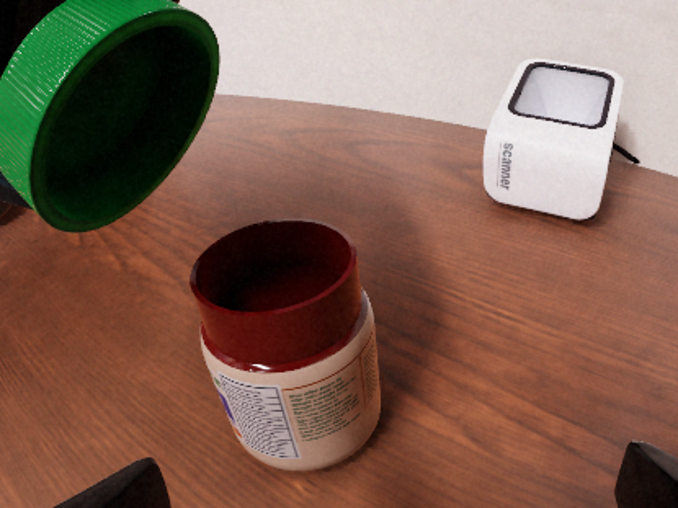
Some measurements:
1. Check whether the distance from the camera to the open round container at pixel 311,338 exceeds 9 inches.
no
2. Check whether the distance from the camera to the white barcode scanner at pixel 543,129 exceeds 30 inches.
no
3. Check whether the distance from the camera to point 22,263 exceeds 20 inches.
no
